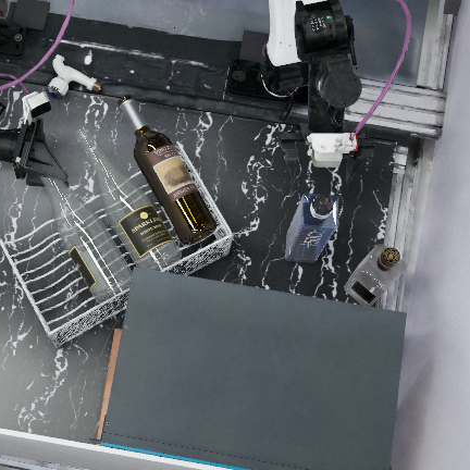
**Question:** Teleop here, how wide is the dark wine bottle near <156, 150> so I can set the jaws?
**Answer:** ~7 centimetres

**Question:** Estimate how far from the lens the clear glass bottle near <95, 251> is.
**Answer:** ~192 centimetres

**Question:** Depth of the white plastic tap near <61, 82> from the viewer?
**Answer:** ~216 centimetres

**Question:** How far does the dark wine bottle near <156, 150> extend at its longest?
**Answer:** ~30 centimetres

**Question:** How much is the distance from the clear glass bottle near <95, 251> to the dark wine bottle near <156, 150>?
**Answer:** ~21 centimetres

